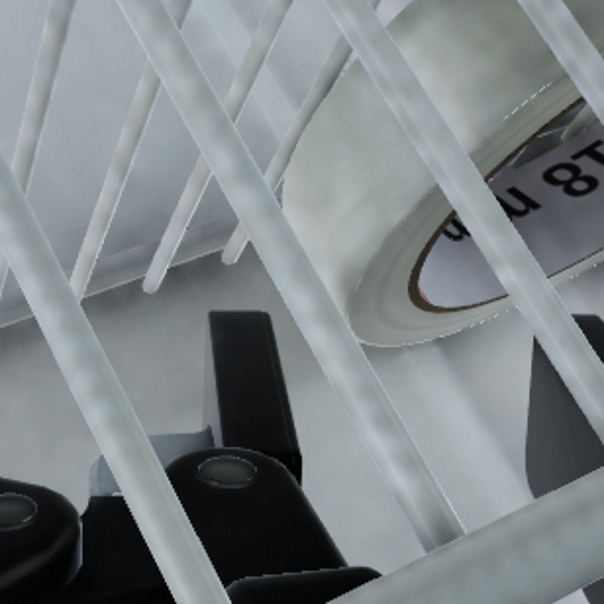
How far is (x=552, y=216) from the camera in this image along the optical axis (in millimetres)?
237

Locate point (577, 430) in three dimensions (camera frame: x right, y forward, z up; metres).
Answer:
(0.028, 0.158, -0.013)

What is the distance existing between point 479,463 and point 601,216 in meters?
0.04

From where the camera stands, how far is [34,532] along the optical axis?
0.12 metres

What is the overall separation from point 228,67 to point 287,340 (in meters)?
0.05

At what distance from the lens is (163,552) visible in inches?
2.82

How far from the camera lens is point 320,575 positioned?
104 mm

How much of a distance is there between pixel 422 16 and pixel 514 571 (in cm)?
10.0

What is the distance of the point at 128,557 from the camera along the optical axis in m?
0.12

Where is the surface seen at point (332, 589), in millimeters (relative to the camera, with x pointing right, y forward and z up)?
(2, 103, -19)

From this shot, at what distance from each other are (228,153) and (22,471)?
0.12m

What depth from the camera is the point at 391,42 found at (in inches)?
3.55

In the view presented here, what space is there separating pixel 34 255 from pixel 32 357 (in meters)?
0.13

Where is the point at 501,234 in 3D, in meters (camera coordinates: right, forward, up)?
(0.011, 0.086, 0.004)

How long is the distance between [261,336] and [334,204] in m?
0.03

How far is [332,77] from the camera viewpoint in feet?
0.57

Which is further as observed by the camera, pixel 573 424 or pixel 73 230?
pixel 73 230

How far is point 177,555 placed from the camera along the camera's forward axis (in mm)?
71

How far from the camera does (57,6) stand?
129mm
